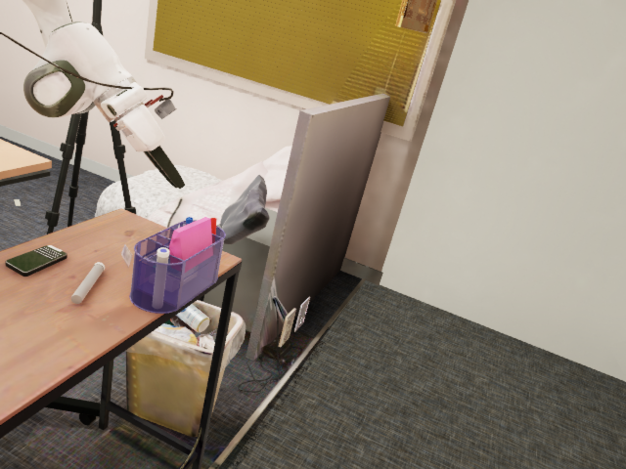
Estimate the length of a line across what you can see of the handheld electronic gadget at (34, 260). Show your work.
True size ≈ 10.3 cm
Edge pixels: (12, 269), (62, 251)
Size in the image = √((62 - 12)² + (269 - 251)²) = 53 px
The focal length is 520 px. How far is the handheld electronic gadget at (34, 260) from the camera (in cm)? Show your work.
Distance from the camera = focal length × true size / size in the image = 520 × 10.3 / 53 = 101.1 cm
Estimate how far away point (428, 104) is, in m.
2.494
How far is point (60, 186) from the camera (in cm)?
173.3
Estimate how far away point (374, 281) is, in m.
2.879
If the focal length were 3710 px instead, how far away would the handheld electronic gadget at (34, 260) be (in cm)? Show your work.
Distance from the camera = focal length × true size / size in the image = 3710 × 10.3 / 53 = 721.0 cm
